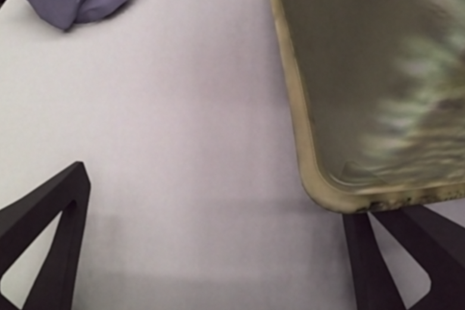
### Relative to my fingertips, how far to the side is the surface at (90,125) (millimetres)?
Left 63 millimeters.

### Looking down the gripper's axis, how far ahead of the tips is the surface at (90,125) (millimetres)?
41 millimeters.

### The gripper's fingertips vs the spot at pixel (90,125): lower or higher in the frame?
Lower.

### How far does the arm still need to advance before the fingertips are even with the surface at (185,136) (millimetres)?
35 millimeters.

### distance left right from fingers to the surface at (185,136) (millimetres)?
Left 14 millimeters.

